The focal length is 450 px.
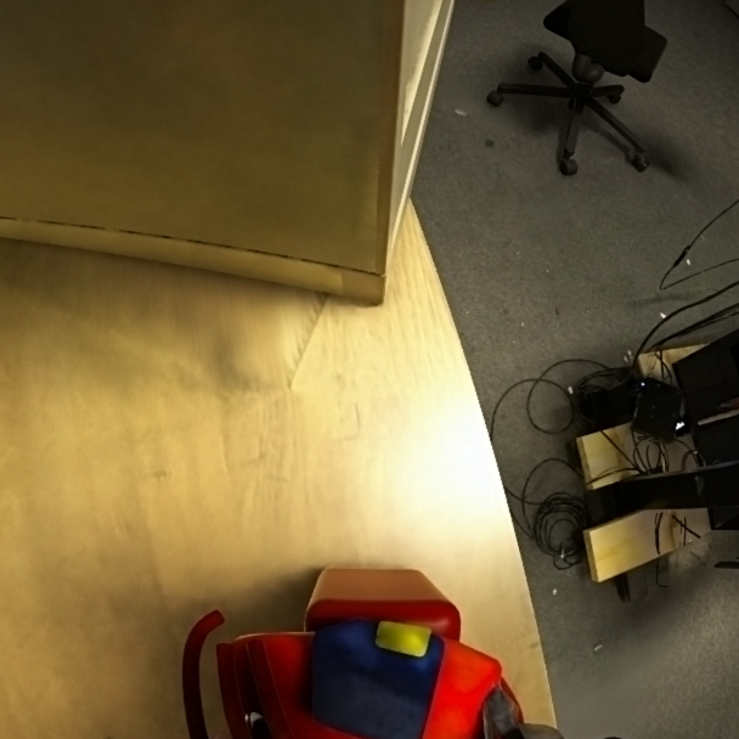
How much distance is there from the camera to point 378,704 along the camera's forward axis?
10.4cm

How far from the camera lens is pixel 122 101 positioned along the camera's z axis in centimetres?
13.9

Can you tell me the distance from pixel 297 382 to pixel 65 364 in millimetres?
171

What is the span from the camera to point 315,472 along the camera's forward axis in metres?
0.25

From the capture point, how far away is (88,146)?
16.9 centimetres

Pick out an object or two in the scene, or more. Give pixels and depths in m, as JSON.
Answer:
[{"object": "chair", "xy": [599, 44], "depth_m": 0.937}, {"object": "small black box", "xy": [654, 405], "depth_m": 0.995}]

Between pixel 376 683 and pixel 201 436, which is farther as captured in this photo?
pixel 201 436

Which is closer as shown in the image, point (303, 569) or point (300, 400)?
point (303, 569)

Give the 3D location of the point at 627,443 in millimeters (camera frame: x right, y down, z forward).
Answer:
(666, 192, 1032)

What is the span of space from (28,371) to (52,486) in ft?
0.29

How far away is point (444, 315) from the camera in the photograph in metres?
0.28

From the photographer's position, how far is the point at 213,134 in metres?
0.15

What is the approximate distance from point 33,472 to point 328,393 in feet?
0.71

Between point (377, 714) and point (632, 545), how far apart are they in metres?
1.14

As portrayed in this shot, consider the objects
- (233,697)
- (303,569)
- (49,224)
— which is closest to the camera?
(233,697)

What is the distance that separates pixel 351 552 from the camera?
0.24m

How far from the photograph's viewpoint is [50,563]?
0.23 m

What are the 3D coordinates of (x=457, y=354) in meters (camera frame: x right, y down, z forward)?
(0.054, -0.009, 0.273)
